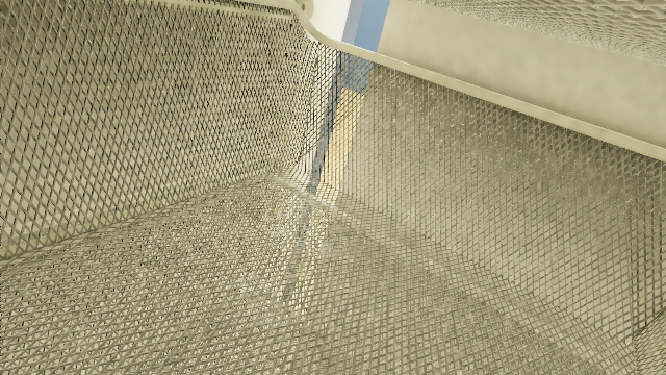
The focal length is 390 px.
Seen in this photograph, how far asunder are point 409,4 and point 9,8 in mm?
330

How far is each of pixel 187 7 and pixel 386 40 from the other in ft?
0.699

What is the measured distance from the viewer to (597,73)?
1.083 ft

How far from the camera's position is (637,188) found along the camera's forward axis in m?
0.305

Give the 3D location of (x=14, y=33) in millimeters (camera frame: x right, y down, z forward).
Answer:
(-174, -84, 214)

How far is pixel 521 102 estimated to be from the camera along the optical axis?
1.118 feet

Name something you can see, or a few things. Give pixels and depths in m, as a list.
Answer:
- basket [323, 39]: 0.431 m

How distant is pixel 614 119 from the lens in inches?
13.06

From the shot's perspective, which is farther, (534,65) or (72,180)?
(534,65)

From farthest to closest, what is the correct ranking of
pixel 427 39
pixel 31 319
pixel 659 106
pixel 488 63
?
pixel 427 39, pixel 488 63, pixel 659 106, pixel 31 319

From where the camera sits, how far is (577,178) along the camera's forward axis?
0.358 m

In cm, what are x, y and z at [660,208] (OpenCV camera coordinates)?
(25.0, 1.6, 30.0)

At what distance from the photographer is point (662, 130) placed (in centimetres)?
31.6

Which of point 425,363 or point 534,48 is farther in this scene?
point 534,48

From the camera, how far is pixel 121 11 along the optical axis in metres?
0.257

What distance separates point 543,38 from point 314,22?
0.275 m

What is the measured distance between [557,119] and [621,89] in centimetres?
5.6

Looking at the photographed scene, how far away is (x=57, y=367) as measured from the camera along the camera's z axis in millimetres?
183
